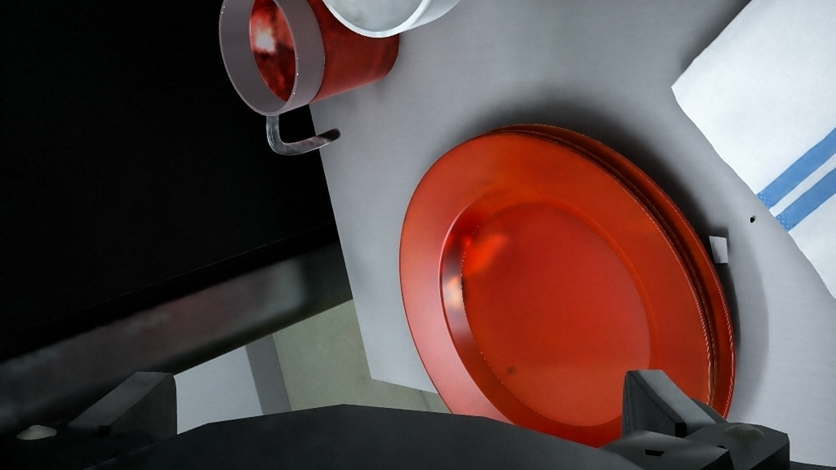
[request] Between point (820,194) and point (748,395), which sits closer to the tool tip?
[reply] point (820,194)
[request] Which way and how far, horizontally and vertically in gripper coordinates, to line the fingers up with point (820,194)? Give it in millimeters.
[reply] right 203 millimetres, up 30 millimetres
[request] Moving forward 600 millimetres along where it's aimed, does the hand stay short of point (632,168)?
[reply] no
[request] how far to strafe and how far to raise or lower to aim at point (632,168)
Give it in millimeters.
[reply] right 128 millimetres, up 41 millimetres
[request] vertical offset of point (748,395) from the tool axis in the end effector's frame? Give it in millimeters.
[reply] down 93 millimetres
